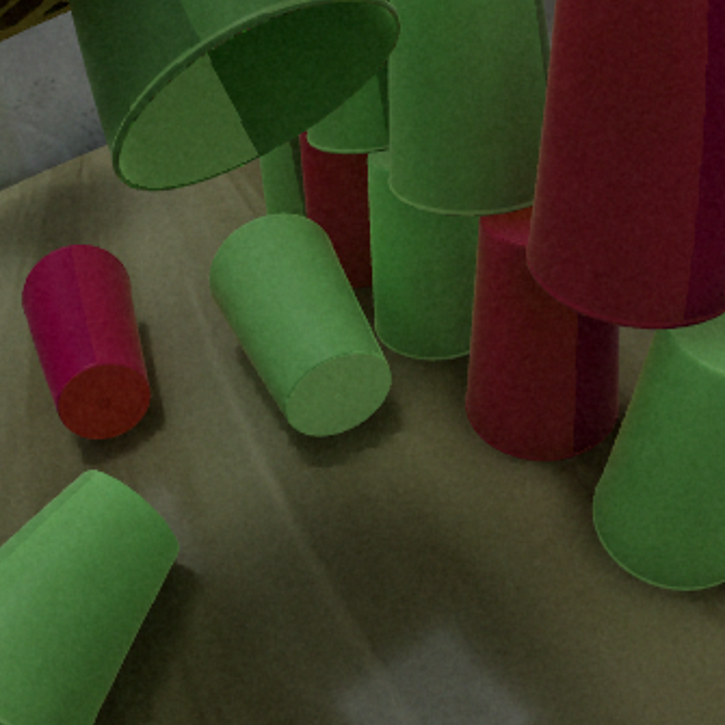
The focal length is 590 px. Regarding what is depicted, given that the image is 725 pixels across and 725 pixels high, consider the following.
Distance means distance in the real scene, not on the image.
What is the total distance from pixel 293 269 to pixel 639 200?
5.75 inches

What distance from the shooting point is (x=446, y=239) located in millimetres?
216

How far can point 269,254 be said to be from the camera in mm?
232

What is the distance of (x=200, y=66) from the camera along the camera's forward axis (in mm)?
125

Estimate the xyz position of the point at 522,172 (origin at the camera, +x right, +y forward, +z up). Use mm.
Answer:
(46, 161, 56)

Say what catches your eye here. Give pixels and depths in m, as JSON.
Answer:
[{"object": "pink cup", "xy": [669, 206], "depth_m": 0.103}]

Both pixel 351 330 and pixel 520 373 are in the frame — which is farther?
pixel 351 330

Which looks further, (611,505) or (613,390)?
(613,390)

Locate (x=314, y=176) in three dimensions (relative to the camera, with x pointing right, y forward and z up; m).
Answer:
(-0.024, 0.269, 0.087)

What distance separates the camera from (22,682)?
12.1cm

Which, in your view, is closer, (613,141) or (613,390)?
(613,141)

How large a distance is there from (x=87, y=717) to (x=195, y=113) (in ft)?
0.533

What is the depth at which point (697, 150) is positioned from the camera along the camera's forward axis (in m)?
0.095

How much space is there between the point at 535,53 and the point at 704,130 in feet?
0.228

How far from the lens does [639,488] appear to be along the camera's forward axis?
14.4 cm

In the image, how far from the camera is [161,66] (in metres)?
0.075

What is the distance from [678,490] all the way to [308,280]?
14.9 centimetres

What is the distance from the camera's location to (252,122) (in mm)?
130
